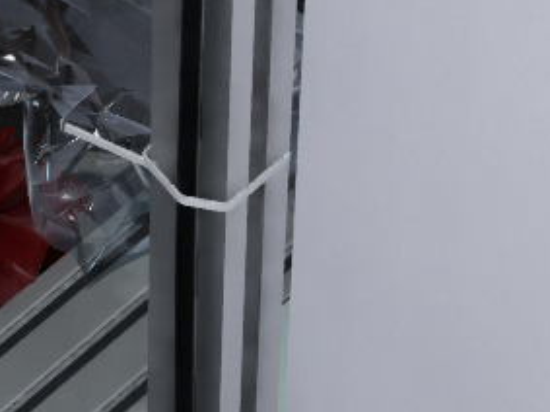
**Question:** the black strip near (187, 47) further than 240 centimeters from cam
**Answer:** no

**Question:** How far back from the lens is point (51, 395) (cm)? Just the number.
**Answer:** 166.7

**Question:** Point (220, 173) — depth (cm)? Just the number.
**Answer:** 114.0

